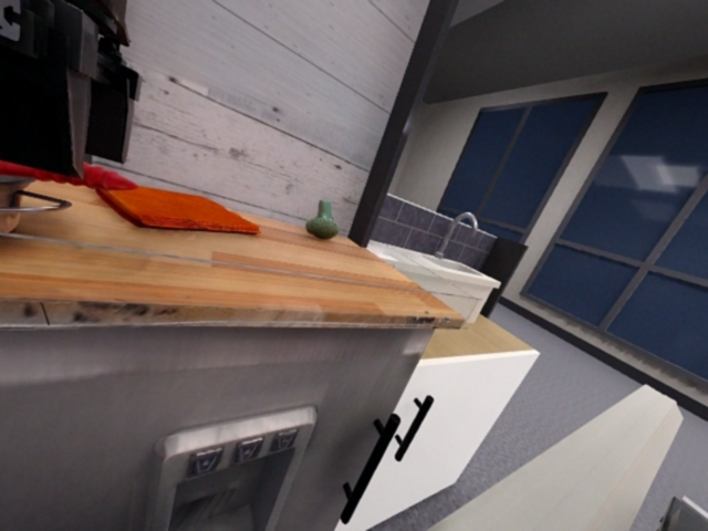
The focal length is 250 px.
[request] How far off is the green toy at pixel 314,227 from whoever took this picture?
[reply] 324 mm
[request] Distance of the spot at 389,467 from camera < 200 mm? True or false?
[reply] false
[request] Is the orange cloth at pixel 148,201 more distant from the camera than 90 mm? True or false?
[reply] true
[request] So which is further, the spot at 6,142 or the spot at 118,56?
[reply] the spot at 118,56
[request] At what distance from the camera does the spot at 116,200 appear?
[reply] 193 mm
